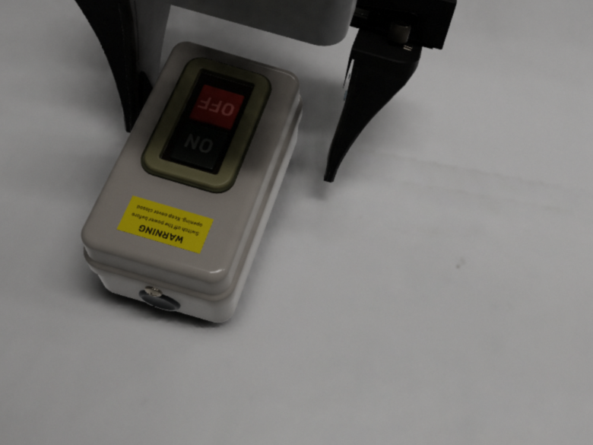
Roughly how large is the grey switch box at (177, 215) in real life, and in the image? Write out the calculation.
Real size: about 10.2 cm
Edge pixels: (146, 302), (236, 55)
Size in pixels = sqrt((236 - 146)^2 + (302 - 55)^2) = 263 px
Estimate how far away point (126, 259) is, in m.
0.25
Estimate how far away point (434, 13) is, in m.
0.26
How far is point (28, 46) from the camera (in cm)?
33.9
